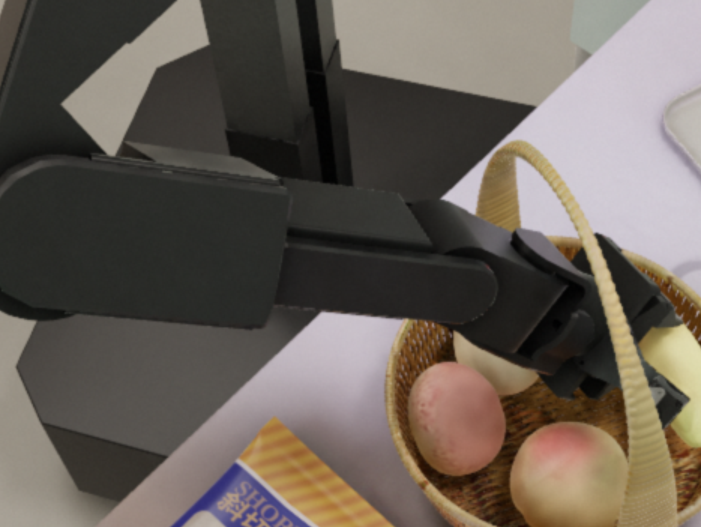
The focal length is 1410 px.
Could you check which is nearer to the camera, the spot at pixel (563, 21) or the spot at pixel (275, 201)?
the spot at pixel (275, 201)
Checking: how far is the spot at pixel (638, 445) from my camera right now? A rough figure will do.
84 centimeters
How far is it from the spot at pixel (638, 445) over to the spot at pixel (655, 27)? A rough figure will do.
56 centimeters
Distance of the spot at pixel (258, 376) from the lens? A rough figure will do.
113 centimeters
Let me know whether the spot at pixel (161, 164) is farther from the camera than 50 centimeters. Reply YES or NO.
YES
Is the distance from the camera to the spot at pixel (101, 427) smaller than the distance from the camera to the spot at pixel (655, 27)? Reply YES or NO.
NO
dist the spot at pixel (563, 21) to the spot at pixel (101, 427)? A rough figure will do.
105 centimeters
